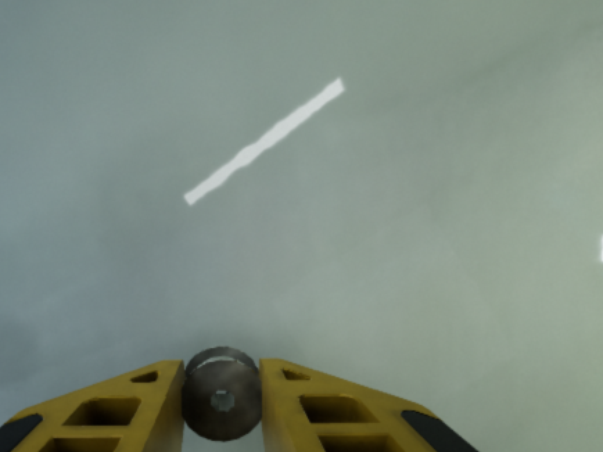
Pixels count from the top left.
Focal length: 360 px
Let me know the depth of the metal bobbin near 229,362. -> about 8.1 cm
Depth reading at the spot at pixel 280,413? -> about 6.0 cm
What's the z-distance of the spot at pixel 273,434 from the camera? -> about 6.7 cm
Estimate the distance that separates the metal bobbin near 229,362 and the spot at pixel 280,413. -> about 2.5 cm
What's the z-distance of the spot at pixel 286,400 from the camera? -> about 6.4 cm
Range to the spot at pixel 22,418? -> about 4.9 cm
Taking 15 cm as the threshold, is the spot at pixel 178,412 beyond it from the camera? (yes/no) -> no
the depth at the spot at pixel 254,415? -> about 8.3 cm
